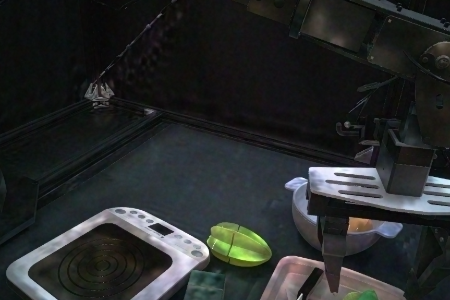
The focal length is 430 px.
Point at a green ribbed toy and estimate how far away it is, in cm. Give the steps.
Location: (219, 249)
Edges: (216, 256), (226, 222)
Size in the image = √((226 − 216)² + (256 − 222)²) = 35 px
Physical size ≈ 4.3 cm
Depth = focal length × physical size / size in the image = 430 × 4.3 / 35 = 52.8 cm
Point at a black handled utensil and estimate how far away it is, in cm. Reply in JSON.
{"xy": [304, 294], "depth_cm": 45.0}
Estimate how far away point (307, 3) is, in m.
0.30
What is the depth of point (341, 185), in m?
0.36
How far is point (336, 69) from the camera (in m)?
0.70
